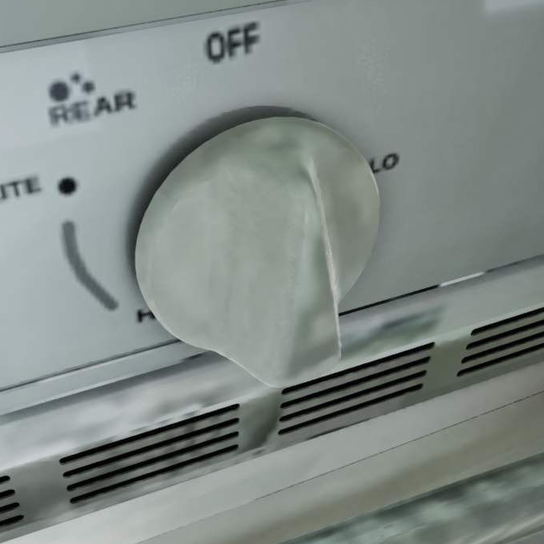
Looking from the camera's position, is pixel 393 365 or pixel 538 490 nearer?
pixel 538 490

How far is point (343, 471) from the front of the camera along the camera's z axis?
0.879ft

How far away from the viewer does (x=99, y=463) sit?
6.87 inches

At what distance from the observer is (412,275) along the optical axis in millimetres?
168

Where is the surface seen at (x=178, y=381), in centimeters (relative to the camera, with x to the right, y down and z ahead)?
(-2.4, 2.8, 16.7)

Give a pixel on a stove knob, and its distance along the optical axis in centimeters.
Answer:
[252,260], 11.3 centimeters

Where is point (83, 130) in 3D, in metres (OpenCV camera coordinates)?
(-0.032, -0.024, 0.107)

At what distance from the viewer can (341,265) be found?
13.3 cm

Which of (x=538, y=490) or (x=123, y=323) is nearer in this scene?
(x=123, y=323)

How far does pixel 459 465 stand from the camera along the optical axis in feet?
1.096

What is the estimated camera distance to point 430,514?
0.516 feet

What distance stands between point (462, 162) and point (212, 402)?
8.6 centimetres

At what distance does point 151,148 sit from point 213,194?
15 millimetres

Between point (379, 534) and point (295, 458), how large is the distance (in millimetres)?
85

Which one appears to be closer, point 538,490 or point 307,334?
point 307,334

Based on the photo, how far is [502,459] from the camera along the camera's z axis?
1.184ft

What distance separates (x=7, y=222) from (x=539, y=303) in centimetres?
16.7

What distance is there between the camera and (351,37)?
4.78 inches
